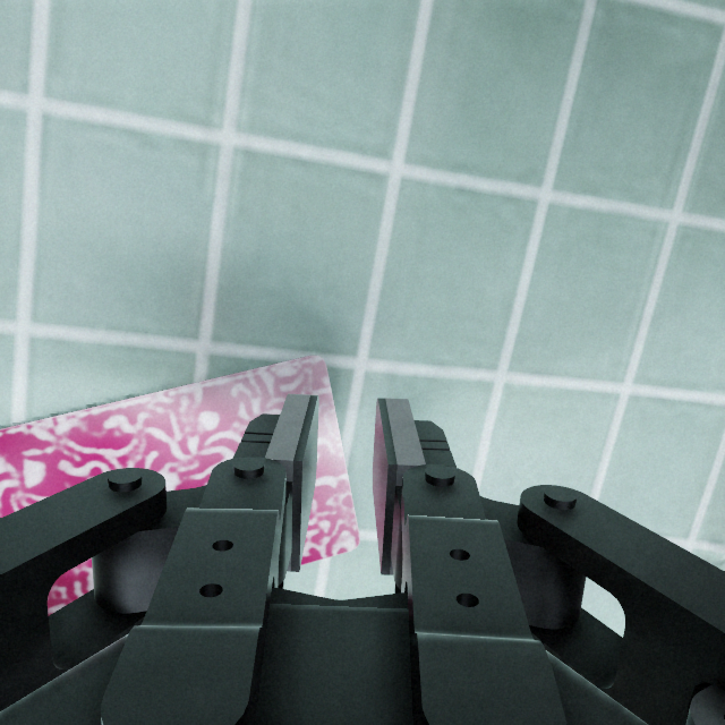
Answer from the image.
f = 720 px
Checking the spot at pixel (x=692, y=215) against the spot at pixel (x=82, y=529), the one with less depth is the spot at pixel (x=82, y=529).
The distance between the lens and the spot at pixel (x=291, y=549) is 12.9 centimeters.
The spot at pixel (x=206, y=211) lies at roughly 15.9 centimeters from the camera.
The depth of the spot at pixel (x=272, y=375) is 17.3 centimeters.
In this image, the depth of the spot at pixel (x=94, y=211) is roughly 15.4 centimeters.
The real-world distance between the spot at pixel (x=206, y=211) and the spot at pixel (x=272, y=375) is approximately 4.1 centimeters.
From where the picture was taken, the spot at pixel (x=501, y=67) is about 16.5 centimeters away.
